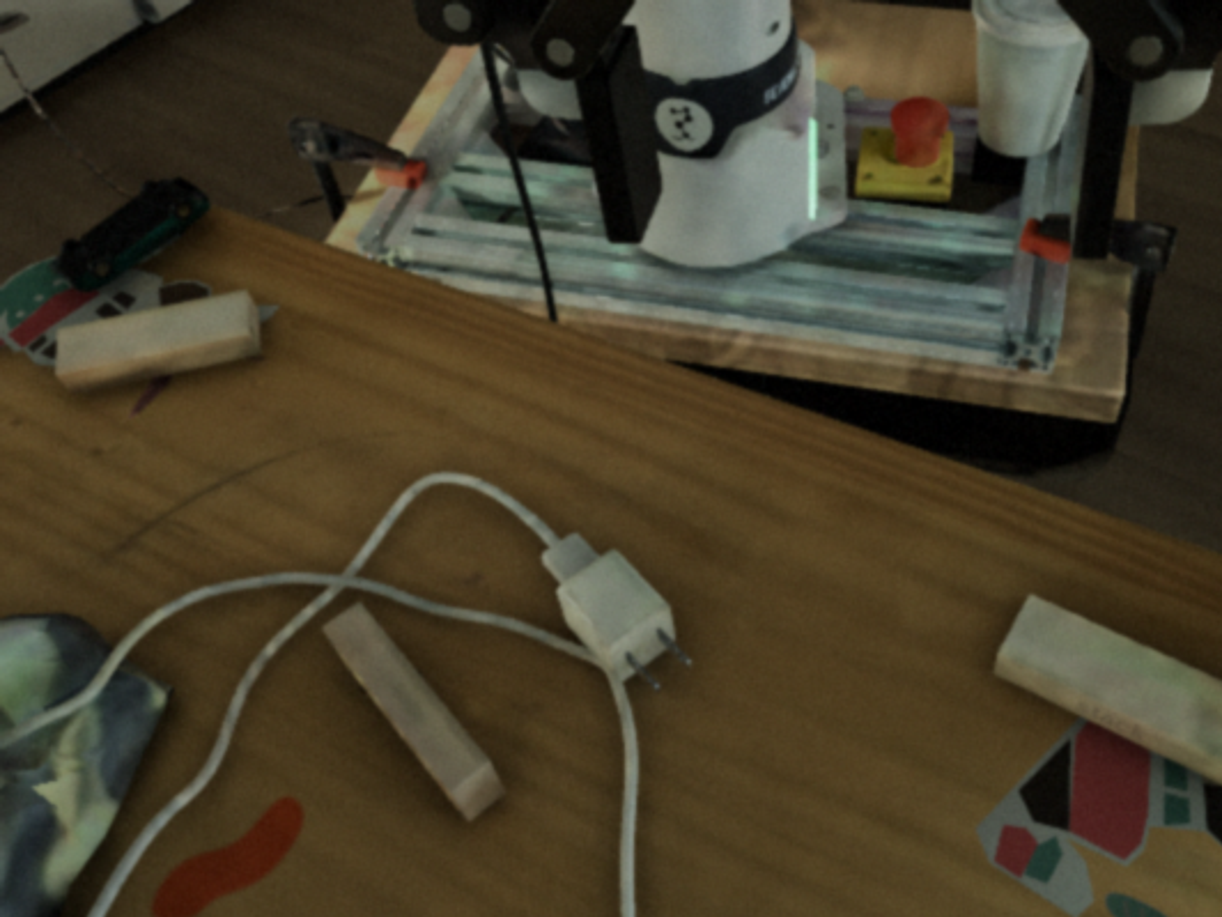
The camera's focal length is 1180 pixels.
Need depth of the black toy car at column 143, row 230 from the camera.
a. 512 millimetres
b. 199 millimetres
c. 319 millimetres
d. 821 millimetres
a. 512 millimetres
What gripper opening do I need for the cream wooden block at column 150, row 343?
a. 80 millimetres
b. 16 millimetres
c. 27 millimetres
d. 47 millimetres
c. 27 millimetres
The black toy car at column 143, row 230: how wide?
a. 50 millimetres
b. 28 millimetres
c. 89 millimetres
b. 28 millimetres
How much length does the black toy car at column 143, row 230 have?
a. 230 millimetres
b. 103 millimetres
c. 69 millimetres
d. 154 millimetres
c. 69 millimetres
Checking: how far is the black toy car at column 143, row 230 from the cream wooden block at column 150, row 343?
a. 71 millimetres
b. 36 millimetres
a. 71 millimetres
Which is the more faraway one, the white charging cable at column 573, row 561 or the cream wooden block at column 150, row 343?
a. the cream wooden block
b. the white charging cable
a. the cream wooden block
